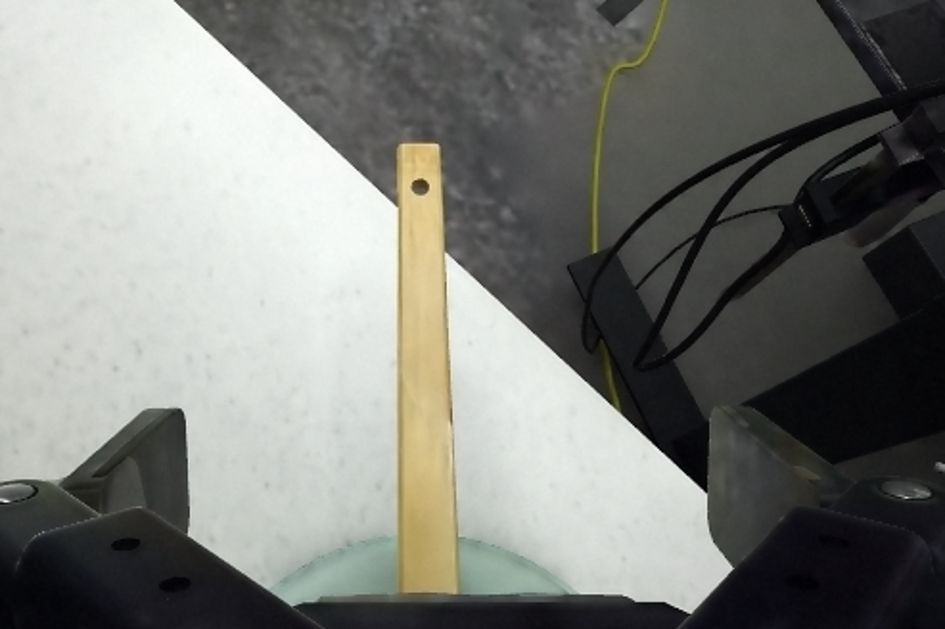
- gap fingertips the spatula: 9 cm
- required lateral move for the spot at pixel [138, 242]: left
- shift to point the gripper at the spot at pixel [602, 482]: right: 7 cm / down: 7 cm
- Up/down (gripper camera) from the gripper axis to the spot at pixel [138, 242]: up
